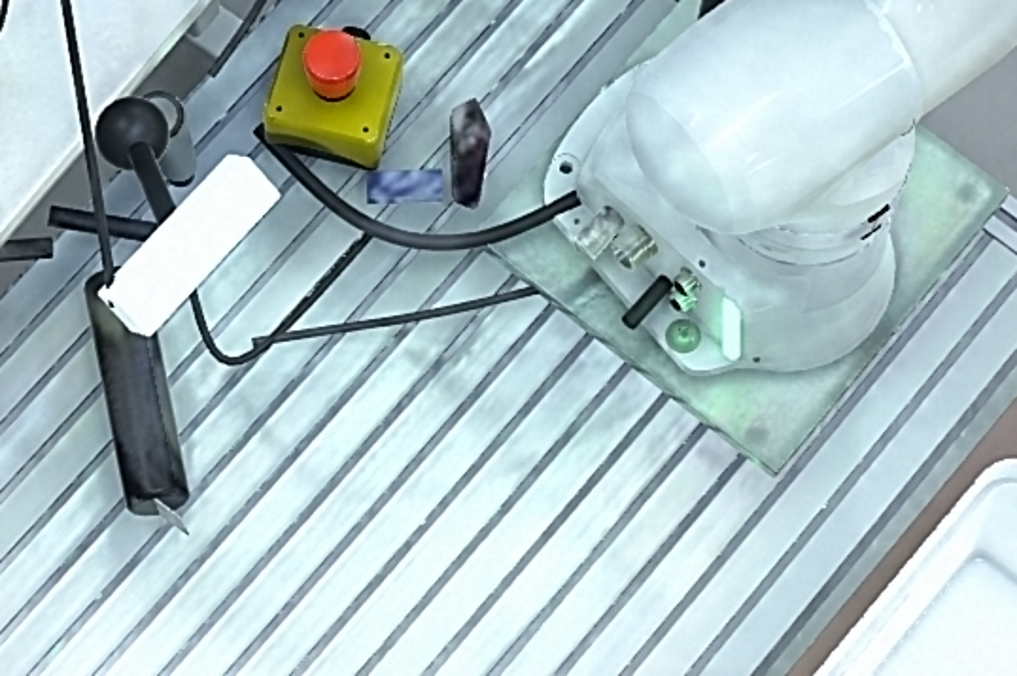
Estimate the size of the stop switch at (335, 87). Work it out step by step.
Actual size: about 9.0 cm
Edges: (315, 158), (353, 26)
Size in the image = sqrt((353 - 315)^2 + (158 - 26)^2) = 137 px
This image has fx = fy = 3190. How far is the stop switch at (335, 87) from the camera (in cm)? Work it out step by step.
Distance = focal length * actual size / size in the image = 3190 * 9.0 / 137 = 209.6 cm
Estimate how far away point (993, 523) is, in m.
1.734
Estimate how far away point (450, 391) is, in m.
1.979
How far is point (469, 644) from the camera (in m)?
1.919
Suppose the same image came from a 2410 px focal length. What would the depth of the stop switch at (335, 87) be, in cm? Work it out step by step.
Distance = focal length * actual size / size in the image = 2410 * 9.0 / 137 = 158.3 cm
